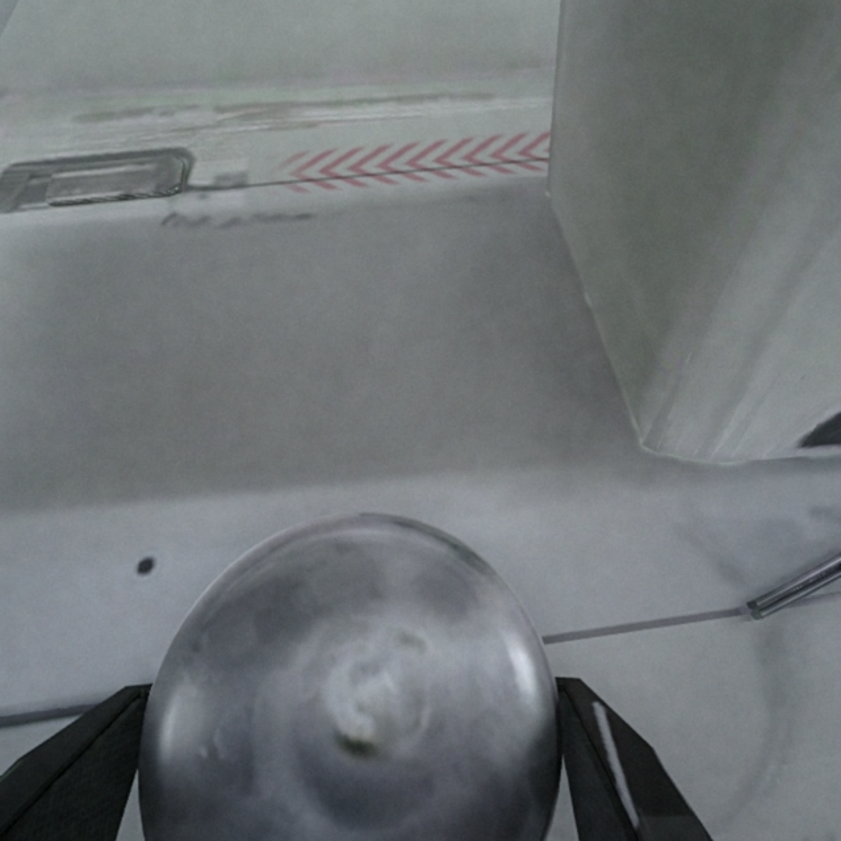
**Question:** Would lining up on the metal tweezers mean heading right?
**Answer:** yep

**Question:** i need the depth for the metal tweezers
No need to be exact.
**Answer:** The metal tweezers sits about 12 centimeters away.

